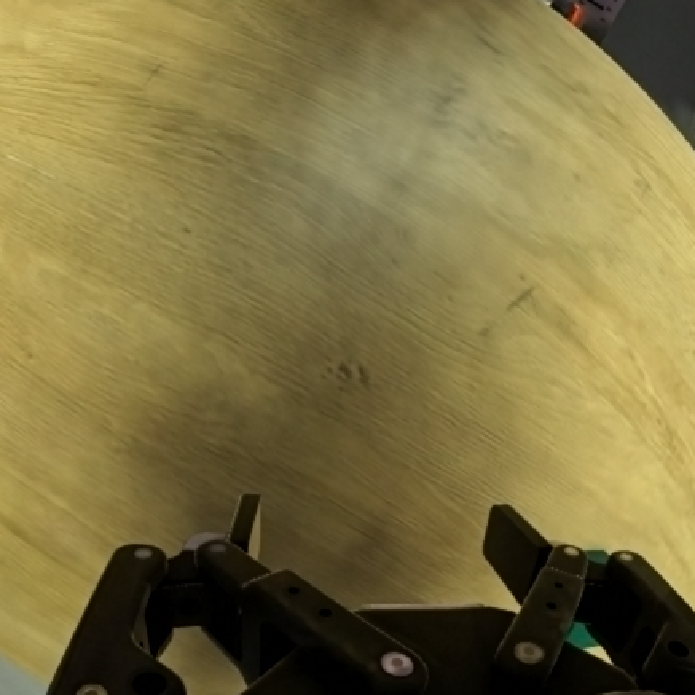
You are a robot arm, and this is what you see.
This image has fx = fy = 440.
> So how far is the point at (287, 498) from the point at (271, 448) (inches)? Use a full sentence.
The vector from the point at (287, 498) to the point at (271, 448) has a length of 1.2 inches.
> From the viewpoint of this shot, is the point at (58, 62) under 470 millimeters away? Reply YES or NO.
YES
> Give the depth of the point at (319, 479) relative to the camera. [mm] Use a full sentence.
Looking through the camera, the point at (319, 479) is about 233 millimeters away.
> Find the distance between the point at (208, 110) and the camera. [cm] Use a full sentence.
The estimated depth of the point at (208, 110) from the camera is 20.8 centimeters.
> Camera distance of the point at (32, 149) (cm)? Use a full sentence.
The range from the camera to the point at (32, 149) is 19.6 centimeters.
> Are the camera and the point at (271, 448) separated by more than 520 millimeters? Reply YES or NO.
NO
